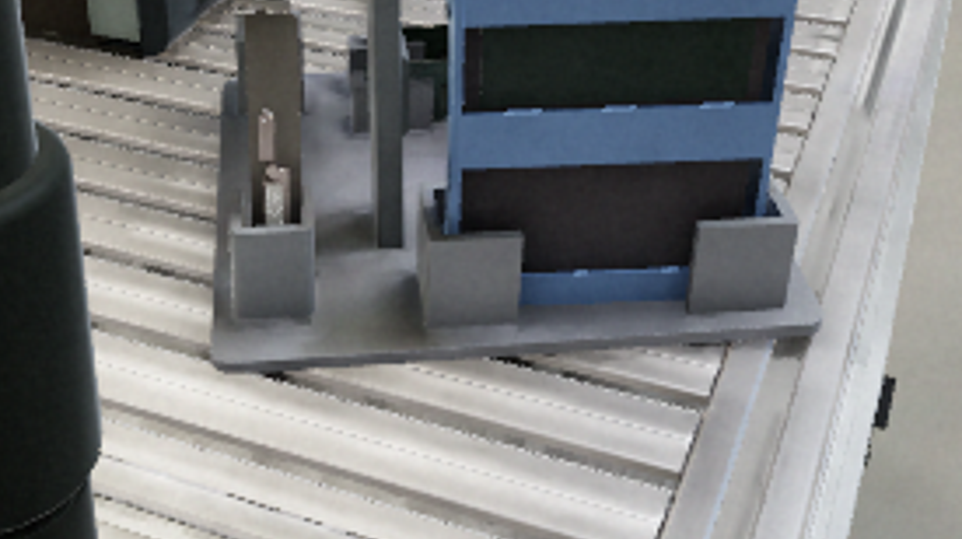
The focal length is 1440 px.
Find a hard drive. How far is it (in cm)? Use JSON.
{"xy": [631, 15], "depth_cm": 46.1}
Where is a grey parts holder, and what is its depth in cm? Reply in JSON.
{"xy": [358, 285], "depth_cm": 54.2}
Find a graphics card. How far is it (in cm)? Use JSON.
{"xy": [274, 131], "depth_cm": 50.7}
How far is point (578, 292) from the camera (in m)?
0.520
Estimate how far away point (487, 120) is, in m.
0.480
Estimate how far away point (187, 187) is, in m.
0.621
